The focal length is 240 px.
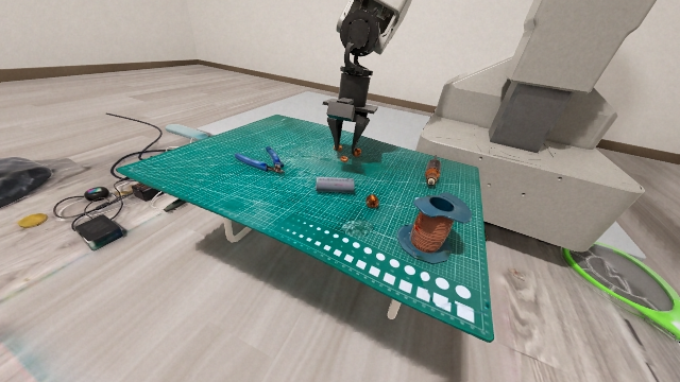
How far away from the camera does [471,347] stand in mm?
481

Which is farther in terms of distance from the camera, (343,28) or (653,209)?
(653,209)

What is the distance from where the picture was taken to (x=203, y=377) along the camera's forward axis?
1.308 ft

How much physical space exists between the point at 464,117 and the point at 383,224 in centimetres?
65.6

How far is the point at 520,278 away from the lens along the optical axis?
633 millimetres

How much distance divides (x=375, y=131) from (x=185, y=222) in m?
1.056

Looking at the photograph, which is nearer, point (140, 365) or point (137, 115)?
point (140, 365)

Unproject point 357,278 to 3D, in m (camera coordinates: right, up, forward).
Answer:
(0.021, -0.103, 0.282)

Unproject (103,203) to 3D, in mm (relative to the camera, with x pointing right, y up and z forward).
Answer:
(-687, -36, 697)

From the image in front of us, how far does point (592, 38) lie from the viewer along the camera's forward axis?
20.04 inches

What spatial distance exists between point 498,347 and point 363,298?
0.284 metres

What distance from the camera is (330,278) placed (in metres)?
0.578

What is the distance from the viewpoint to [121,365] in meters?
0.400

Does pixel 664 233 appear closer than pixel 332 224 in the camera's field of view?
No

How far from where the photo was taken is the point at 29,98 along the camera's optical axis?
131.8cm

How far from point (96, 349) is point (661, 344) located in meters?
1.136

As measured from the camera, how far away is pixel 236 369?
1.350ft
